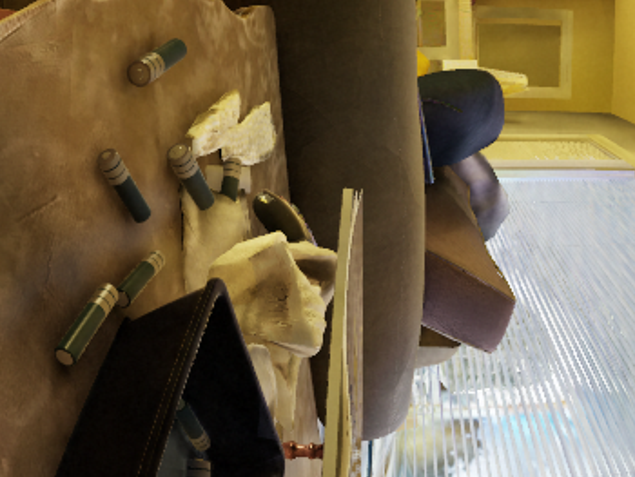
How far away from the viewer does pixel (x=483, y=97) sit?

The depth is 816 mm.

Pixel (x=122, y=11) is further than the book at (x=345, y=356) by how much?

Something like 107 mm.

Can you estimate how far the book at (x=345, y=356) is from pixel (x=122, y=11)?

That's roughly 209 mm.

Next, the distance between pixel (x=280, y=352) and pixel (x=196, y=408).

Just about 78 mm.

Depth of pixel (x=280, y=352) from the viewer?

The depth is 356 mm.

